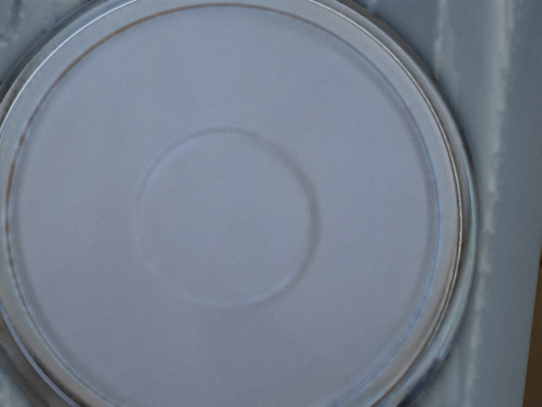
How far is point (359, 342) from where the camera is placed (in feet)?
1.492

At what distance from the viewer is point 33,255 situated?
0.451 meters

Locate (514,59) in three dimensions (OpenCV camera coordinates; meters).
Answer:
(0.094, -0.056, 0.482)

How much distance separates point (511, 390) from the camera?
18.44 inches

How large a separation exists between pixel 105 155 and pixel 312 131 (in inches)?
3.03

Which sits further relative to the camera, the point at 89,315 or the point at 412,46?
the point at 412,46

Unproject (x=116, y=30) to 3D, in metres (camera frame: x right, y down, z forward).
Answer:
(-0.057, -0.064, 0.460)

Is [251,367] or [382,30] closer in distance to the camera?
[251,367]

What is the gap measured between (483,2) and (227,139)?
11.6 centimetres

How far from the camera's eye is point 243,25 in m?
0.465

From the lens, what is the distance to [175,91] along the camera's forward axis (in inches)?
18.14

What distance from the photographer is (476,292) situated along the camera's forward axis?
472mm

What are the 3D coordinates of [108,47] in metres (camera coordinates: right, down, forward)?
(-0.060, -0.058, 0.461)

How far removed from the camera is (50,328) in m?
0.449

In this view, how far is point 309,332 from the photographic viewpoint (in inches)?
17.88

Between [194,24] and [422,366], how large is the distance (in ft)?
0.502

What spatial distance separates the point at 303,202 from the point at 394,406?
0.083m

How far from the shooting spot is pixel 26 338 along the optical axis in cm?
44.6

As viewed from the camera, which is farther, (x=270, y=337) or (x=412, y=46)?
(x=412, y=46)

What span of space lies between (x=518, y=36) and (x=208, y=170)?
5.20 inches

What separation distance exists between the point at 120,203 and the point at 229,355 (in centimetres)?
6.8
